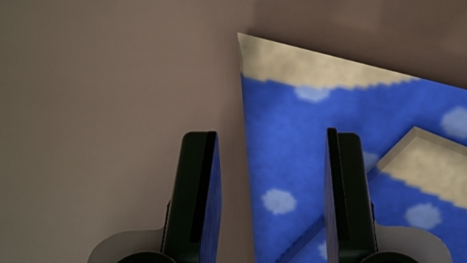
> How far would my fingertips travel in a straight line to get to pixel (75, 84) (cm)?
6.2 centimeters
> How far would my fingertips travel in a straight line to get to pixel (176, 149) (cm)?
4.5 centimeters
> How far would my fingertips travel in a straight line to get to pixel (458, 92) (cm)?
4.6 centimeters
